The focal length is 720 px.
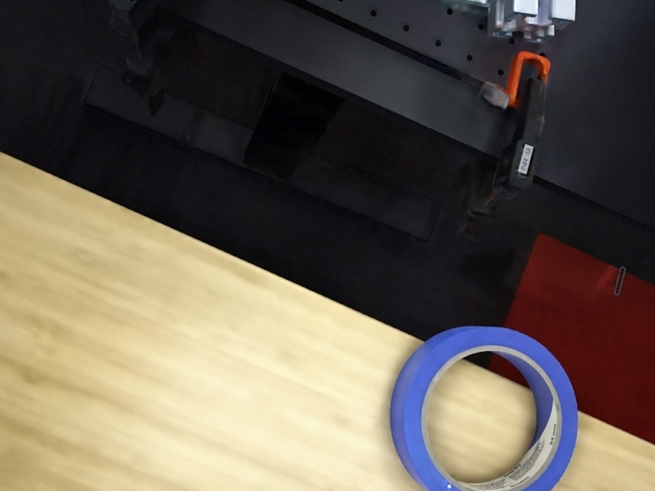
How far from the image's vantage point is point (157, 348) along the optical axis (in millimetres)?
385

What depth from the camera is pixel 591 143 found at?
1.813 feet

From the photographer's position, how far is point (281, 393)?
39.7 cm

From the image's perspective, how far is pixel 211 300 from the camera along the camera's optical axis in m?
0.394

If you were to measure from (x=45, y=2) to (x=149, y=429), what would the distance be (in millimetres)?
1034

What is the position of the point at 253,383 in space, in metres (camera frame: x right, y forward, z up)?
(-0.041, 0.394, -0.076)

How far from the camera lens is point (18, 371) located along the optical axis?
0.369 metres

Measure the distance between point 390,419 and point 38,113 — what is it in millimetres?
980

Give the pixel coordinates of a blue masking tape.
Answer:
(559, 433)

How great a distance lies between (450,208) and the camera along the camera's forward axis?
1.311m

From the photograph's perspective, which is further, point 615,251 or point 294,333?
point 615,251

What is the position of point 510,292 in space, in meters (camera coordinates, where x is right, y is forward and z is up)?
(0.331, 1.319, -0.085)

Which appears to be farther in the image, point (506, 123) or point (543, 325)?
point (543, 325)

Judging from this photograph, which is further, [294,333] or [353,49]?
[353,49]

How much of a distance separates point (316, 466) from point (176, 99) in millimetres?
854

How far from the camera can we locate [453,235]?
4.289ft

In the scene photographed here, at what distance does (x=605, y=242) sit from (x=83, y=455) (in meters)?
1.191

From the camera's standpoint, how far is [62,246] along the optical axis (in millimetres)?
381
